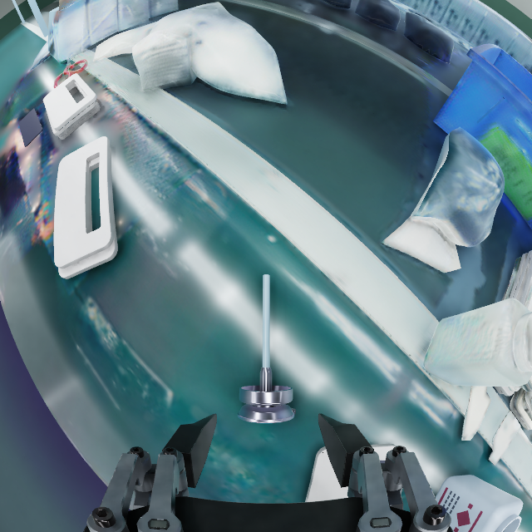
- left-right and up-down from the tool axis to the spot at pixel x=440, y=485: 186 mm right / 136 mm down
- left-right and up-down from the tool axis to the white rail at x=289, y=207: 21 mm right / 158 mm up
- left-right and up-down from the tool axis to the plastic bag at x=450, y=195: 164 mm right / 161 mm up
